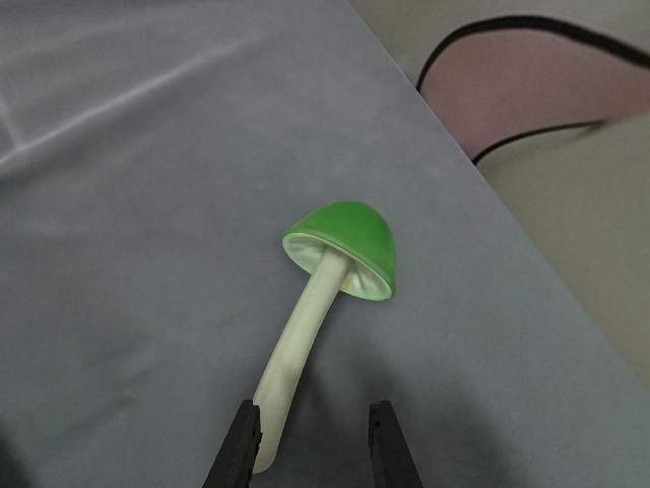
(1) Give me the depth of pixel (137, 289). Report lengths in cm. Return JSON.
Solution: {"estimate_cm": 15.4}
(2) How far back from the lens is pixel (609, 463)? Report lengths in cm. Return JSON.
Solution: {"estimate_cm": 18.3}
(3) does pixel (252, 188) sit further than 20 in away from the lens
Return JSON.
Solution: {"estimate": false}
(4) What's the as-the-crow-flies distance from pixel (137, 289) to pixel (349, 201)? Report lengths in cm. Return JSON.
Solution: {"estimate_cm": 14.3}
